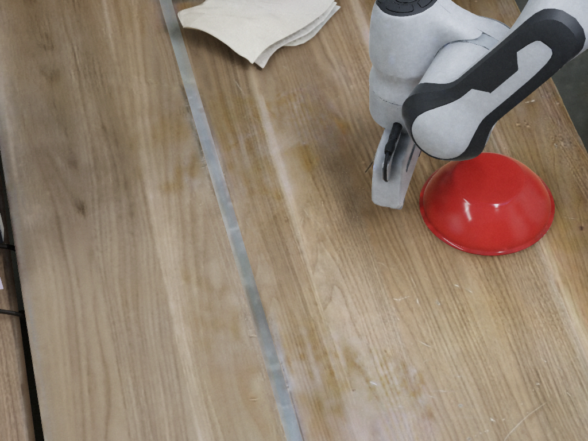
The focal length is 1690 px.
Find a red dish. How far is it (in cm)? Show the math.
Pixel: (475, 201)
Endpoints: (424, 223), (548, 188)
Size in pixels = √((548 - 424)² + (223 - 188)²) = 129 px
Real size ≈ 15.9 cm
Distance = focal length × real size / size in pixels = 1690 × 15.9 / 129 = 208.3 cm
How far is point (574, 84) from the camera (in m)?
2.993
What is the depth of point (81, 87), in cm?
224.2
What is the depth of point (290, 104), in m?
2.213
